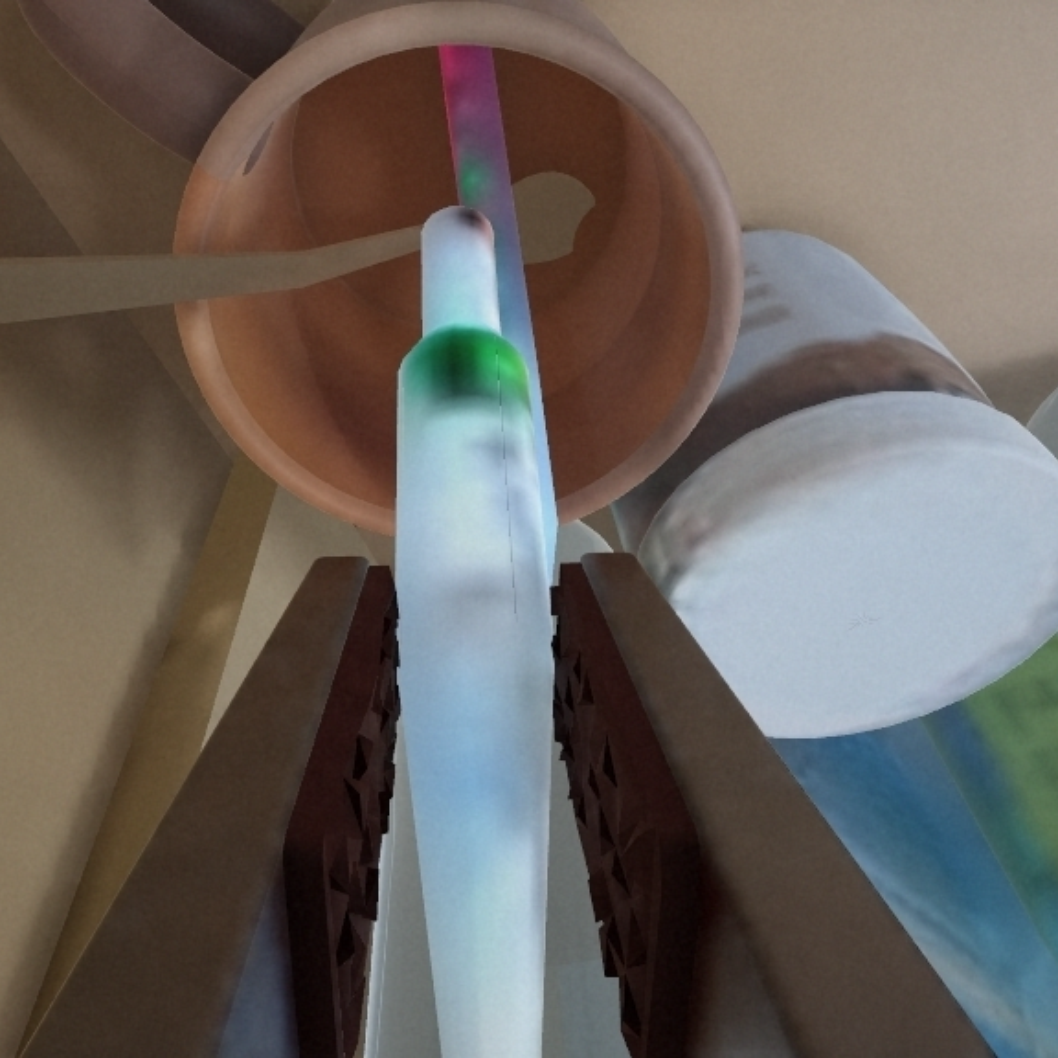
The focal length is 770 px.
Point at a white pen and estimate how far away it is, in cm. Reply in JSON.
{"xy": [471, 382], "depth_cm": 8.4}
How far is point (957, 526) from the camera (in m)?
0.14
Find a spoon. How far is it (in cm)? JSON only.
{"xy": [90, 283], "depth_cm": 10.3}
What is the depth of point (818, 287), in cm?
16.8
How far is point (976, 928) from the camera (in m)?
0.23
